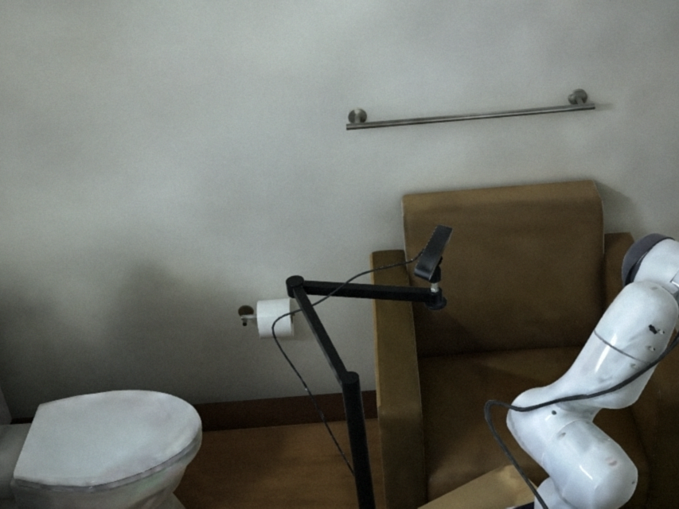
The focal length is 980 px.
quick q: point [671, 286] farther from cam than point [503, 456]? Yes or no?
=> no
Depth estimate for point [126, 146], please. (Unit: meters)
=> About 2.79 m from the camera.
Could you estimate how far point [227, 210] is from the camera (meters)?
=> It's 2.91 m away.
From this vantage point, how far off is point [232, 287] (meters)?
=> Approximately 3.06 m.
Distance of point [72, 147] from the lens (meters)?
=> 2.79 m, roughly.
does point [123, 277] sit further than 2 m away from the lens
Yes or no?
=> yes
